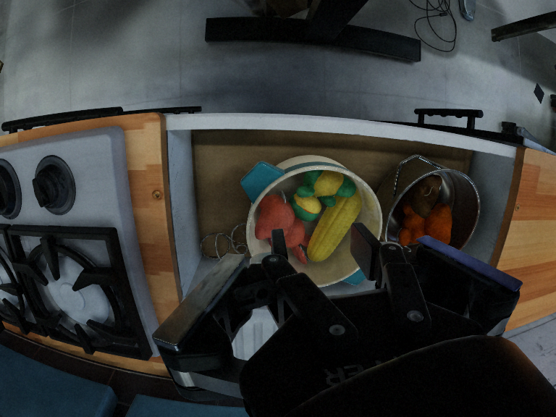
the depth at the yellow toy corn seen at column 342, row 221 in centimeters? Round it.
around 27 centimeters
Say which is more distant from the camera: the small yellow green plush frog seen at column 306, row 205 or the surface at column 398, row 253.
the small yellow green plush frog seen at column 306, row 205
Find the distance between the surface at column 35, row 380 and the camera. I need it in centimeters. Round it.
around 17 centimeters
How far is the surface at column 469, row 231 from where the picture was taken in centimeters? Round it.
around 26 centimeters
